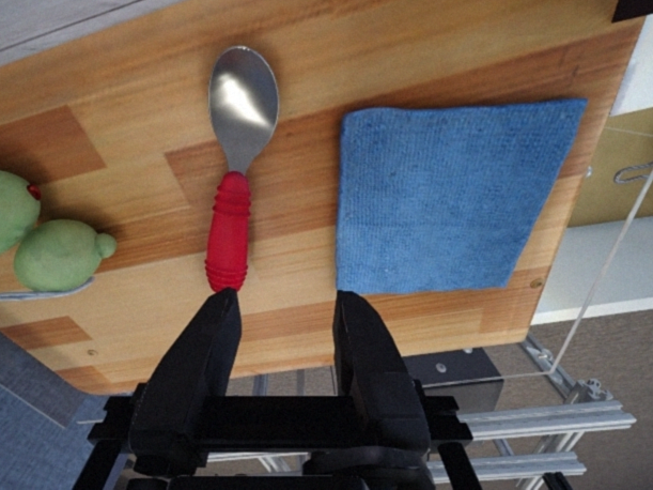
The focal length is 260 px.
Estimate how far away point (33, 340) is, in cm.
20.3
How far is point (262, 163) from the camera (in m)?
0.125
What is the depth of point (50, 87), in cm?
10.9
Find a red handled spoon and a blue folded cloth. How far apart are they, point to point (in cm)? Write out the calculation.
Red handled spoon: pixel (236, 125), depth ≈ 11.5 cm
Blue folded cloth: pixel (430, 198), depth ≈ 12.7 cm
Difference across the image ≈ 9.9 cm
Depth difference = 12.7 - 11.5 = 1.2 cm
Total distance = sqrt(difference across the image^2 + depth difference^2) = sqrt(9.9^2 + 1.2^2) = 10.0 cm
